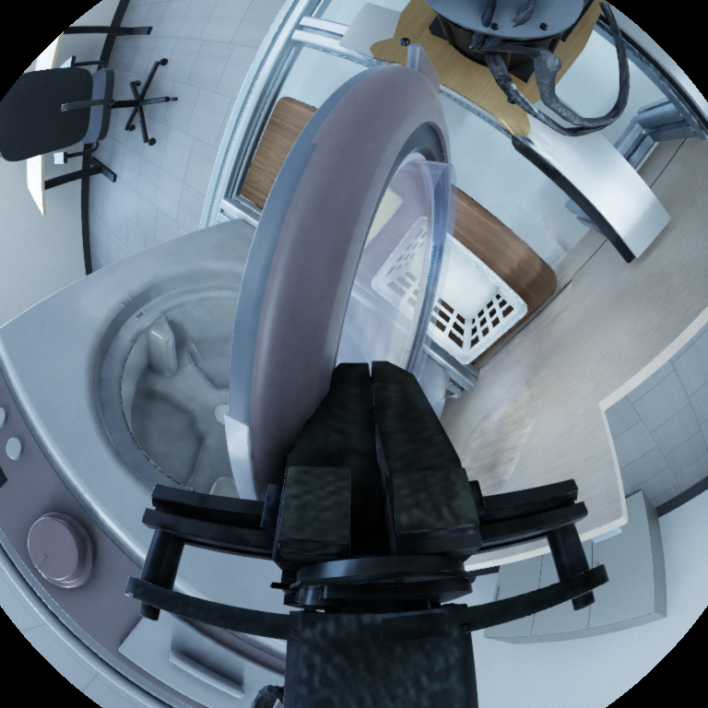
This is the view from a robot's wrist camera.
sideways move needed to align with the washing machine door at (375, 242) in centimetres? Answer in a sentence. Answer: It comes to 0.2cm to the right.
What lateral offset do the fingertips have to make up to be aligned with the white basket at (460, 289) in centimetres? Answer in a sentence. Answer: It's 12.8cm to the right.
How far ahead along the tool axis is the white basket from the TCP in centimetres? Tell me briefly. Answer: Around 26.6cm forward.
What is the depth gap between the gripper fingertips and the washing machine door at (375, 242), along the approach direction only in centimetres? Tell me briefly. Answer: Roughly 2.1cm ahead of the tips.
Is the point at (279, 147) to the gripper's left or to its right? Tell me briefly. Answer: Confirmed: left.
gap between jaw tips and the point at (401, 75) in centimetres? Tell me briefly. Answer: 9.7cm from the fingertips.
I need the approach-axis distance from the fingertips to the point at (279, 147). I need it in centimetres. Answer in a sentence. Answer: I'd say 37.6cm.
